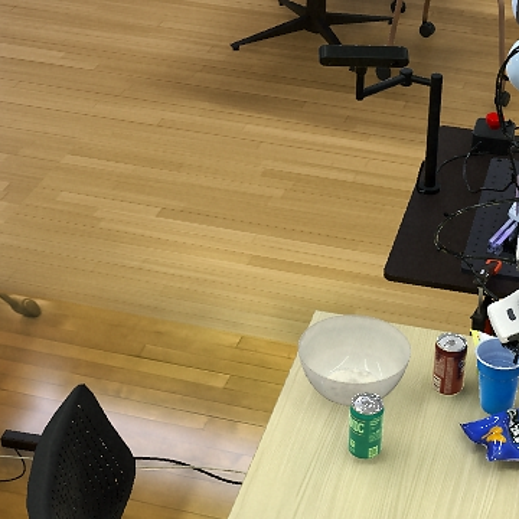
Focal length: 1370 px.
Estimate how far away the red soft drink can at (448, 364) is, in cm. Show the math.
Physical size ≈ 11.4 cm
Endpoints: (446, 396), (452, 333)
Size in pixels = sqrt((452 - 446)^2 + (396 - 333)^2) = 63 px
Depth = focal length * physical size / size in pixels = 1370 * 11.4 / 63 = 247.9 cm
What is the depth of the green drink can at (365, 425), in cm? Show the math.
Physical size ≈ 11.2 cm
Endpoints: (363, 459), (368, 393)
Size in pixels = sqrt((368 - 363)^2 + (459 - 393)^2) = 66 px
Depth = focal length * physical size / size in pixels = 1370 * 11.2 / 66 = 232.5 cm
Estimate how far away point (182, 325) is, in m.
3.82
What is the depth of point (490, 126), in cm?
308.6
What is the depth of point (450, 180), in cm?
298.3
